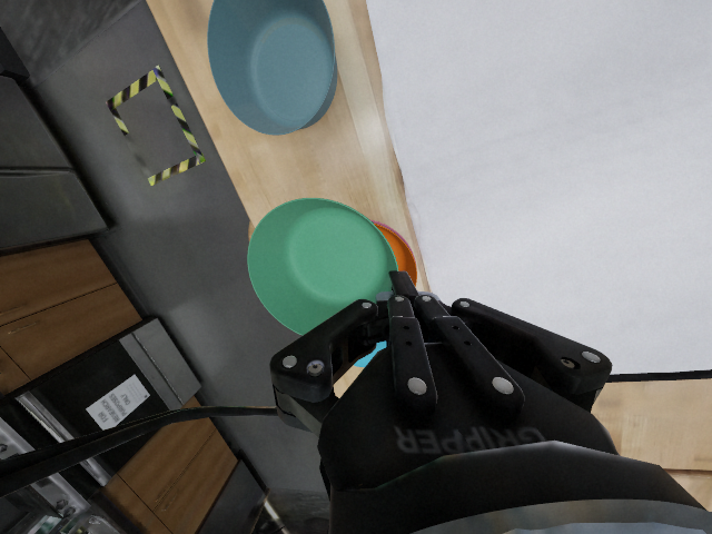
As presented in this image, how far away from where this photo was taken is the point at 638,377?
0.287 meters

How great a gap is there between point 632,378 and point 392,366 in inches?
15.89

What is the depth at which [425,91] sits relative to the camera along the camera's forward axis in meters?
0.225

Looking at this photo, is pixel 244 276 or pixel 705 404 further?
pixel 244 276

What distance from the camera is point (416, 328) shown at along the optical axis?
0.094 meters

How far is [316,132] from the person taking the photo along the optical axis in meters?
0.261

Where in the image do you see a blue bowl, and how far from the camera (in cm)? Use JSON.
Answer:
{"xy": [250, 49], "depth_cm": 23.7}

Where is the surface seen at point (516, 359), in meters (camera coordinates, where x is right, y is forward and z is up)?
(0.076, 0.110, -0.044)

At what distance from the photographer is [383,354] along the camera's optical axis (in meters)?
0.091

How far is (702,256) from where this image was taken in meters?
0.227

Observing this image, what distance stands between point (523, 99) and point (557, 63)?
1.24 inches

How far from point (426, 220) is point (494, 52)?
0.155 meters

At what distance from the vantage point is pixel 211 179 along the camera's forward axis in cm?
141.3

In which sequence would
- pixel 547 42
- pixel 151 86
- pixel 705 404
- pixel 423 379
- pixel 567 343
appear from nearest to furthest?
pixel 423 379, pixel 567 343, pixel 547 42, pixel 705 404, pixel 151 86

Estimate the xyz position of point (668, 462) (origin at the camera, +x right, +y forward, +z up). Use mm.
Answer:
(442, 327, -276)

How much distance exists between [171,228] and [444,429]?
204.8 centimetres

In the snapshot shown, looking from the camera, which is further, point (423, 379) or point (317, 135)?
point (317, 135)

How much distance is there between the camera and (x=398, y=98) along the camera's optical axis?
0.758 feet
